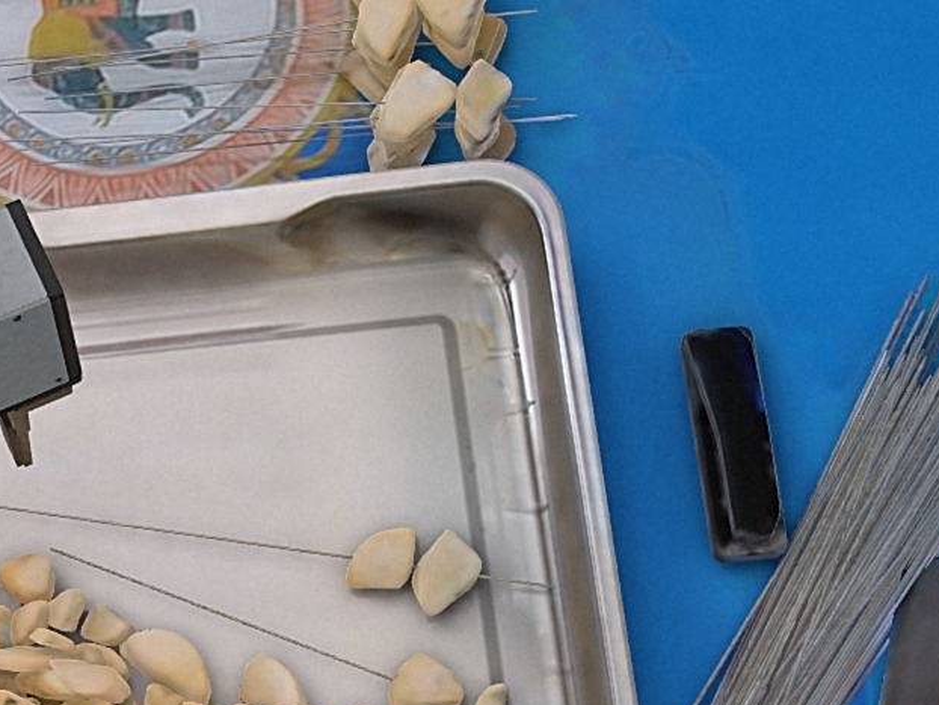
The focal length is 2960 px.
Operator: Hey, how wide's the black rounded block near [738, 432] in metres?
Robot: Around 0.04 meters.
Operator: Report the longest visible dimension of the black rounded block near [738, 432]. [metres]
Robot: Around 0.12 meters.
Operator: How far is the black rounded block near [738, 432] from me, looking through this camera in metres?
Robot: Around 1.46 meters.
